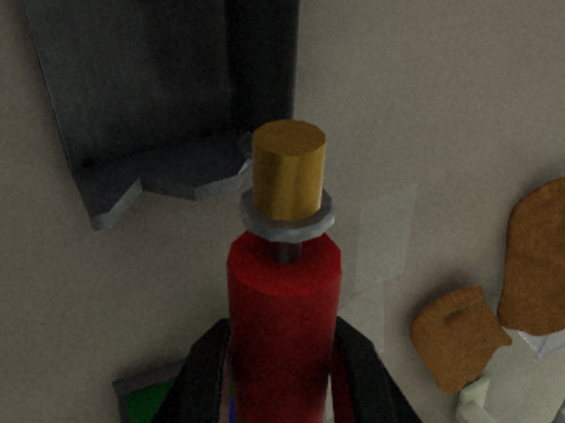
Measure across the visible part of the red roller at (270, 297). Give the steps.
Actual span ≈ 2.6 cm
Edges: (227, 297), (338, 297)
Apparent span = 338 - 227 = 111 px
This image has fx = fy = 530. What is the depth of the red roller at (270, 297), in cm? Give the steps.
Distance from the camera = focal length × actual span / apparent span = 530 × 2.6 / 111 = 12.4 cm
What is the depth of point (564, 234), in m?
0.417
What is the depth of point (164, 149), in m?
0.228
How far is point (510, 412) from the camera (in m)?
0.701
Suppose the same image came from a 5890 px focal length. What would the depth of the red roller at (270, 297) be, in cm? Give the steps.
Distance from the camera = focal length × actual span / apparent span = 5890 × 2.6 / 111 = 138.0 cm
